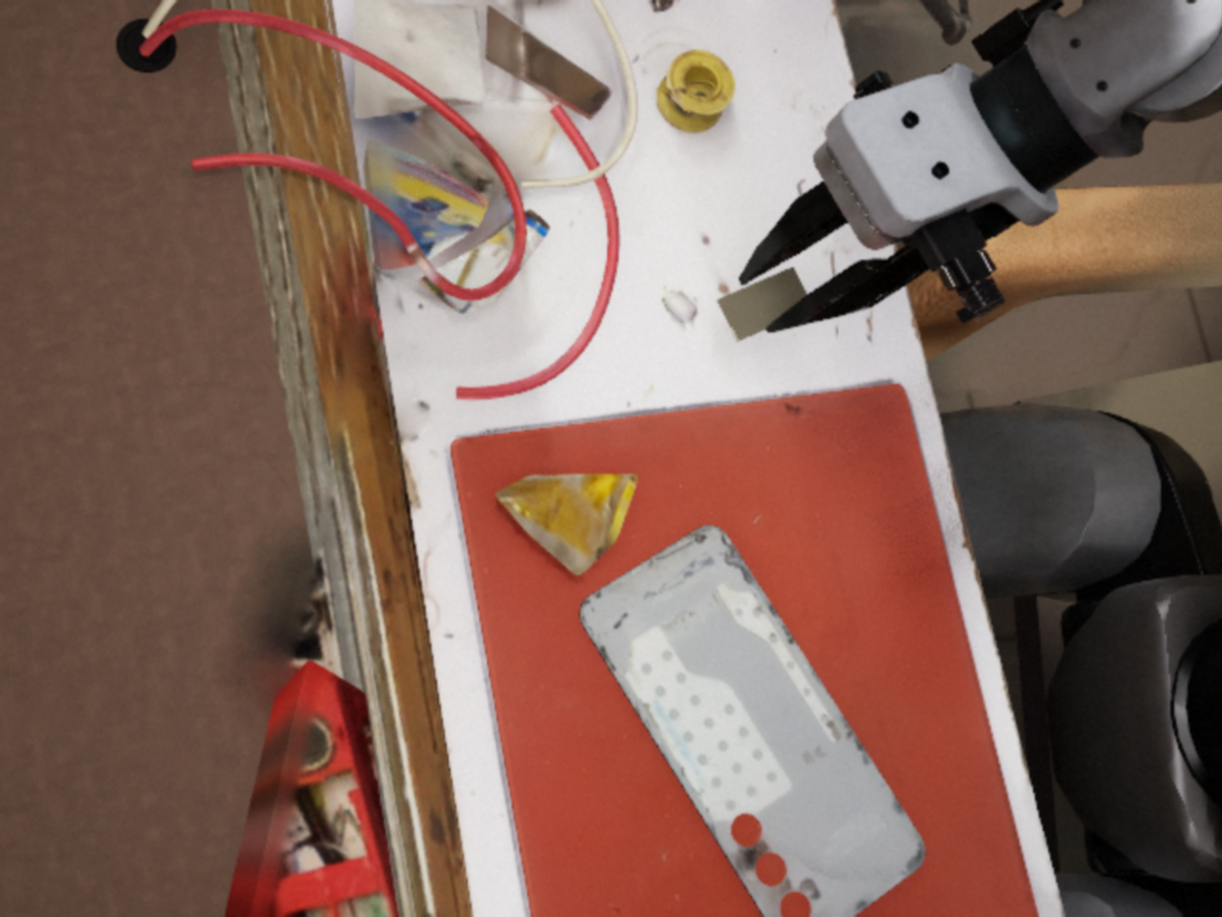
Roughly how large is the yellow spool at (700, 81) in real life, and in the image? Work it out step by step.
Physical size ≈ 3.5 cm
Endpoints: (672, 125), (717, 56)
Size in pixels = sqrt((717 - 672)^2 + (125 - 56)^2) = 82 px
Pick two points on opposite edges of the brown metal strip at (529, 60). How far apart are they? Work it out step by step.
Physical size ≈ 6.0 cm
Endpoints: (487, 32), (599, 109)
Size in pixels = sqrt((599 - 487)^2 + (109 - 32)^2) = 136 px
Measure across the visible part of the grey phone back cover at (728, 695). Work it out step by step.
Physical size ≈ 16.1 cm
Endpoints: (645, 562), (862, 910)
Size in pixels = sqrt((862 - 645)^2 + (910 - 562)^2) = 410 px
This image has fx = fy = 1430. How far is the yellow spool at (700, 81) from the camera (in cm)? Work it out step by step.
Distance = focal length * physical size / size in pixels = 1430 * 3.5 / 82 = 61.0 cm
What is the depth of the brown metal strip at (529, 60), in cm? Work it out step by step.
Distance = focal length * physical size / size in pixels = 1430 * 6.0 / 136 = 63.1 cm
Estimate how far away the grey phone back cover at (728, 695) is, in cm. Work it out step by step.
Distance = focal length * physical size / size in pixels = 1430 * 16.1 / 410 = 56.2 cm
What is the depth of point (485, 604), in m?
0.566
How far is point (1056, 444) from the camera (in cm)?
68.9
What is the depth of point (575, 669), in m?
0.566
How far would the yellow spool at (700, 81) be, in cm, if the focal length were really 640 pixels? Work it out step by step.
Distance = focal length * physical size / size in pixels = 640 * 3.5 / 82 = 27.3 cm
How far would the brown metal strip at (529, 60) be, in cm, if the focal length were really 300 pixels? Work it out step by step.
Distance = focal length * physical size / size in pixels = 300 * 6.0 / 136 = 13.2 cm
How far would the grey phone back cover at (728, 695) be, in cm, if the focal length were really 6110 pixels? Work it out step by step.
Distance = focal length * physical size / size in pixels = 6110 * 16.1 / 410 = 239.9 cm
